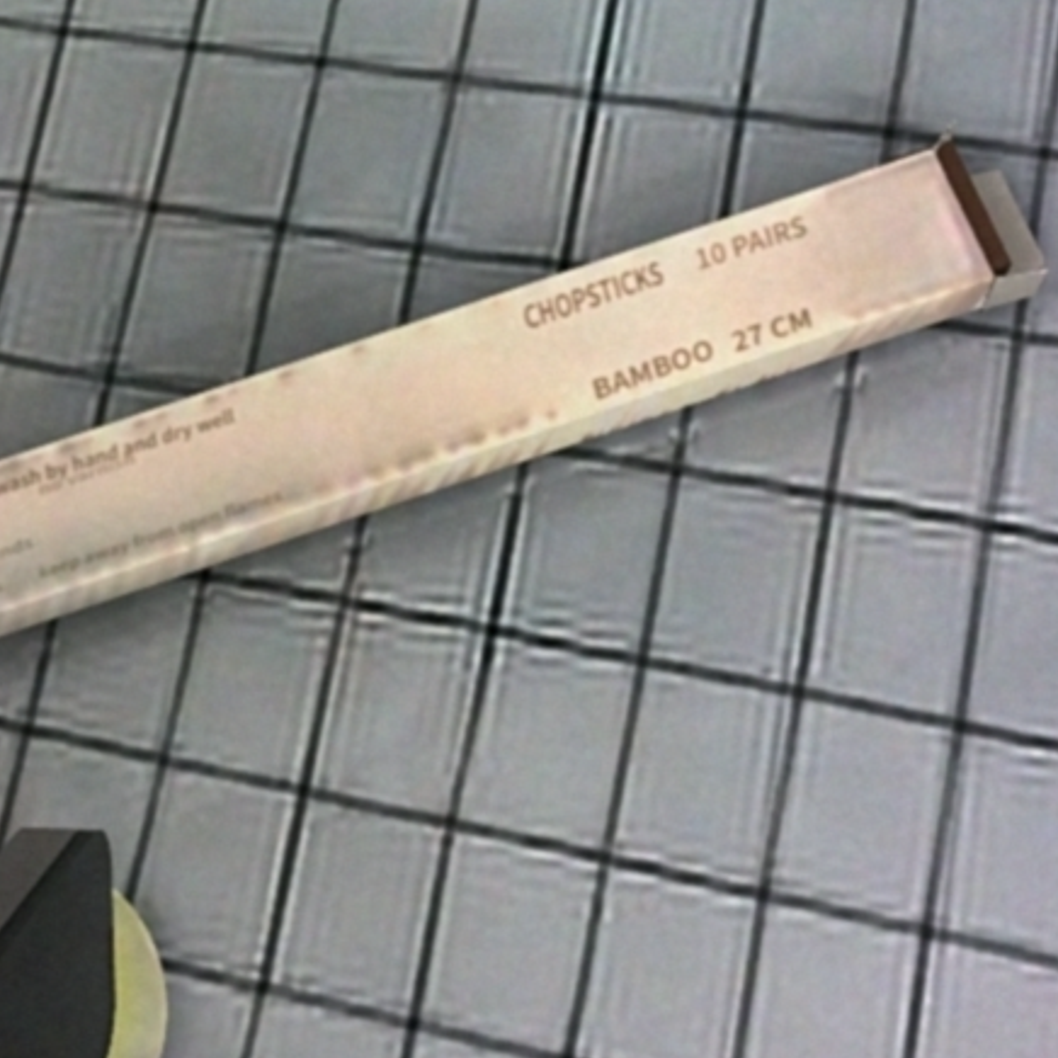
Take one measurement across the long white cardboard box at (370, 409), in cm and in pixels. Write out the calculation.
Real size ≈ 4.2 cm
Edge pixels: (349, 344), (401, 501)
Size in the image = √((401 − 349)² + (501 − 344)²) = 165 px
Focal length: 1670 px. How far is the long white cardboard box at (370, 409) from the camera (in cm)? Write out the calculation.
Distance from the camera = focal length × real size ÷ size in the image = 1670 × 4.2 ÷ 165 = 42.5 cm
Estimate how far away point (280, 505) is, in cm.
40.5
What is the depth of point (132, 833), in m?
0.421
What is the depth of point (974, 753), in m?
0.393
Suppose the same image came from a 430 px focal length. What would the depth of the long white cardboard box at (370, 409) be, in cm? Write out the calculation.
Distance from the camera = focal length × real size ÷ size in the image = 430 × 4.2 ÷ 165 = 10.9 cm
